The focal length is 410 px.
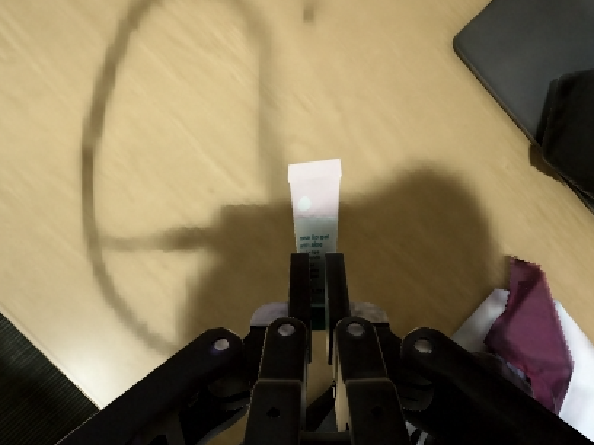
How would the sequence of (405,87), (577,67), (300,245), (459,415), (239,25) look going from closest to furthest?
(459,415), (300,245), (239,25), (405,87), (577,67)

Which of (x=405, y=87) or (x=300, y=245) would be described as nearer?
(x=300, y=245)

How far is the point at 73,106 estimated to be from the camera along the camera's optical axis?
0.262 metres

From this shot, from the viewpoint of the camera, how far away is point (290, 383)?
0.098m

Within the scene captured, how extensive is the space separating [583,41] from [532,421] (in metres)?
0.384

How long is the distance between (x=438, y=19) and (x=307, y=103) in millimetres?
137

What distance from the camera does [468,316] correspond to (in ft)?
0.979

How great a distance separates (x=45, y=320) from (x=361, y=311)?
199mm

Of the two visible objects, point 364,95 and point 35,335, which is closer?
point 35,335

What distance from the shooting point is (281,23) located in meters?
0.302

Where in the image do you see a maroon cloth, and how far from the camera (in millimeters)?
[537, 354], 277 millimeters

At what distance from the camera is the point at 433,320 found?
0.957ft

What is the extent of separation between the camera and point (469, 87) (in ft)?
1.082

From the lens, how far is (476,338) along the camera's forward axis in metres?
0.290

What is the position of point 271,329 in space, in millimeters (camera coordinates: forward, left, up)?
(118, 7, -31)

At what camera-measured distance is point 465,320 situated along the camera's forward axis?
0.297m

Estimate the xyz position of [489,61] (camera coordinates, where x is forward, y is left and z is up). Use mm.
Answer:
(329, -154, 128)

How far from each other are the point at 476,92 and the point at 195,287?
263mm
